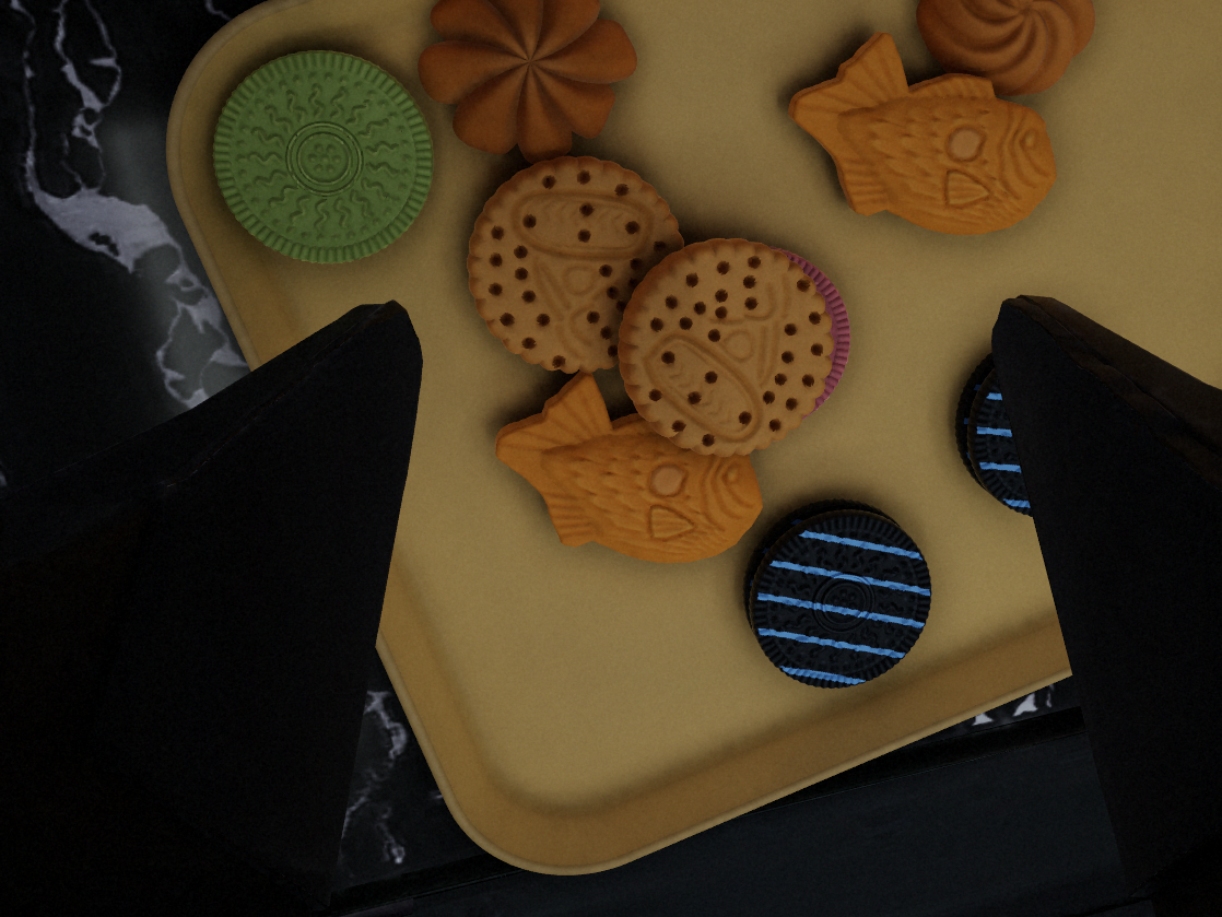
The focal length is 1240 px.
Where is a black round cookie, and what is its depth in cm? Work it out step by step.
Position in the image: (807, 584)
Endpoints: (769, 659), (901, 527)
Span in the image = sqrt((901 - 769)**2 + (659 - 527)**2) = 187 px
Actual span ~ 4.6 cm
Distance from the camera = focal length * actual span / span in the image = 1240 * 4.6 / 187 = 30.5 cm
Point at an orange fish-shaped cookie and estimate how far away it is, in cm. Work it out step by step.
Position in the image: (896, 151)
Endpoints: (800, 90), (1042, 199)
Span in the image = sqrt((1042 - 800)**2 + (199 - 90)**2) = 265 px
Actual span ~ 6.4 cm
Distance from the camera = focal length * actual span / span in the image = 1240 * 6.4 / 265 = 29.9 cm
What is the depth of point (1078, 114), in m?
0.305
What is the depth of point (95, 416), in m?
0.280
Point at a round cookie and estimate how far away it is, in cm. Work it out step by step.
Position in the image: (706, 310)
Endpoints: (725, 239), (725, 456)
Span in the image = 456 - 239 = 217 px
Actual span ~ 4.9 cm
Distance from the camera = focal length * actual span / span in the image = 1240 * 4.9 / 217 = 28.0 cm
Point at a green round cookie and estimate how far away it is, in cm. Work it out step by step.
Position in the image: (349, 176)
Endpoints: (214, 141), (432, 172)
Span in the image = sqrt((432 - 214)**2 + (172 - 141)**2) = 220 px
Actual span ~ 4.5 cm
Distance from the camera = focal length * actual span / span in the image = 1240 * 4.5 / 220 = 25.4 cm
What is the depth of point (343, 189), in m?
0.266
